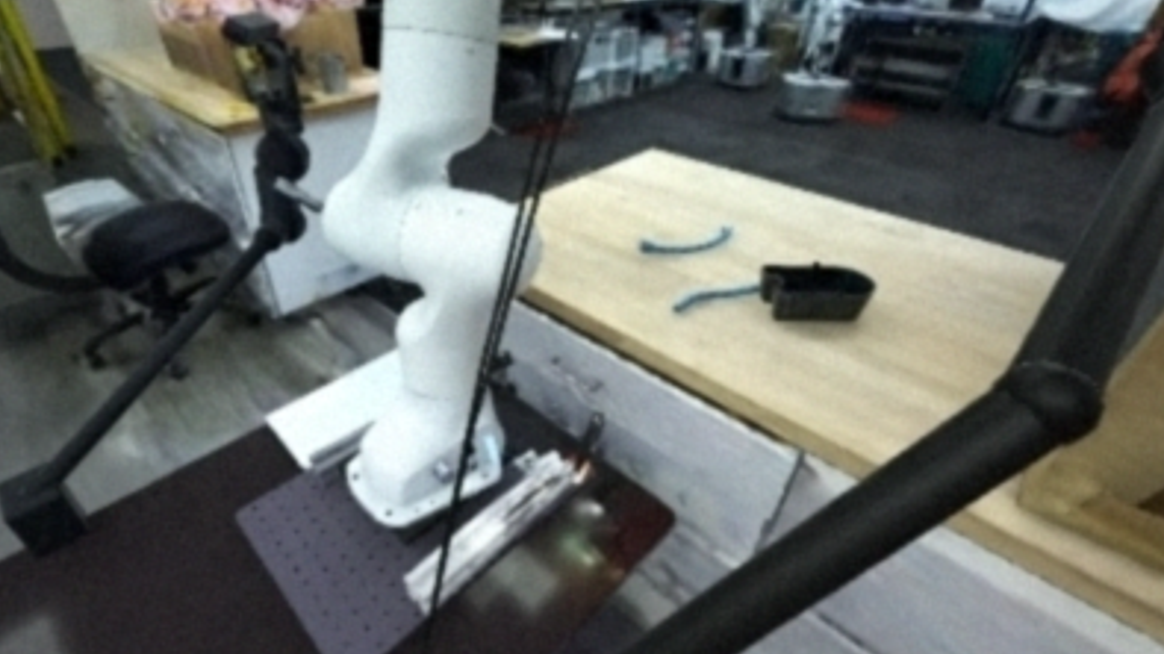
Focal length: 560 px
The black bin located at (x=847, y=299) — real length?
Approx. 18.4 cm.

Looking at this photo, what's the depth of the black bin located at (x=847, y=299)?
Approx. 91.1 cm.

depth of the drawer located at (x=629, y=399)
Approx. 96.2 cm.

